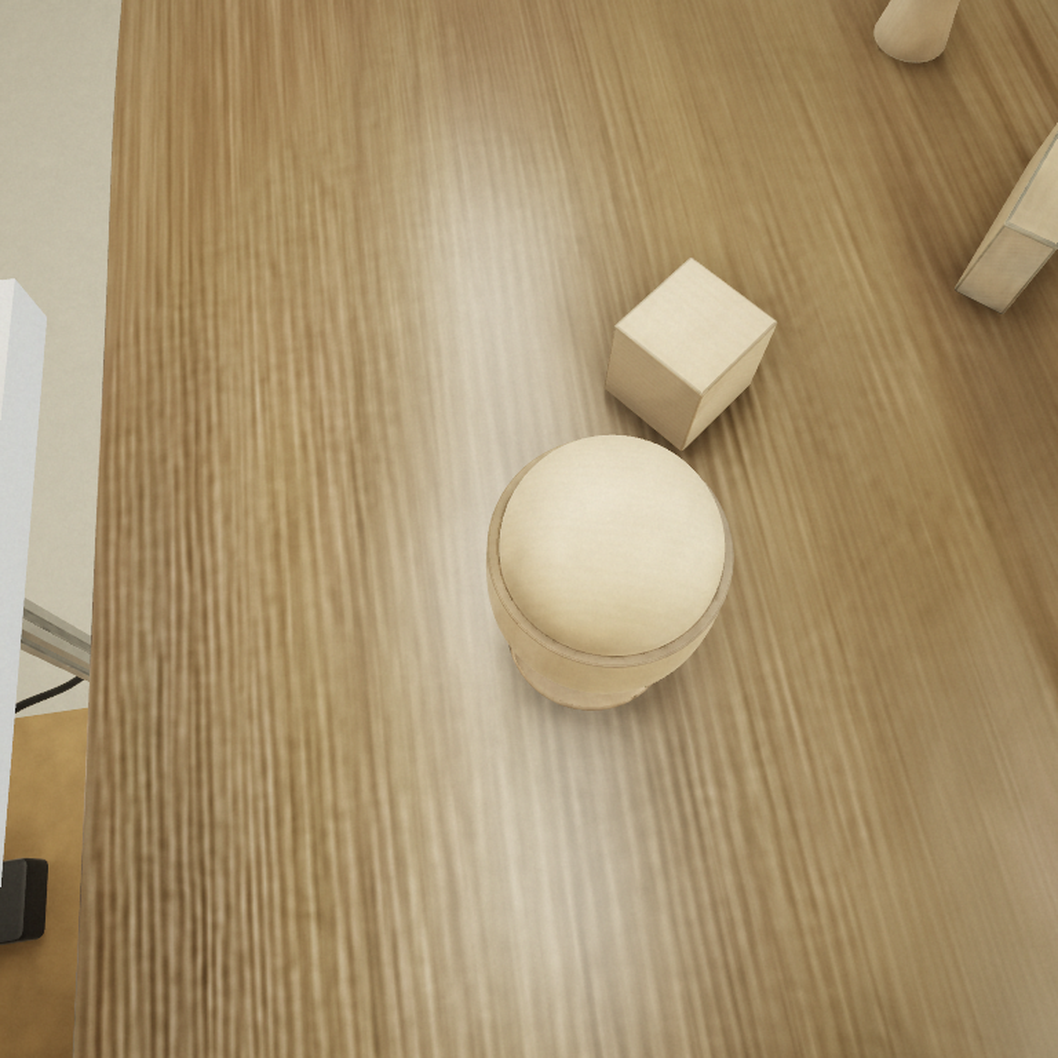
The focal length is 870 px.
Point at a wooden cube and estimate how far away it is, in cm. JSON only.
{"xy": [725, 342], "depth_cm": 21.5}
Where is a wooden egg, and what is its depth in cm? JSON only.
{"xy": [617, 548], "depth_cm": 14.3}
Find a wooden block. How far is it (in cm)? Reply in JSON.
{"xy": [1018, 244], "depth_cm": 23.4}
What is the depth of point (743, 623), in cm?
21.8
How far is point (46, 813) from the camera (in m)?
0.719
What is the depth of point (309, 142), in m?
0.278
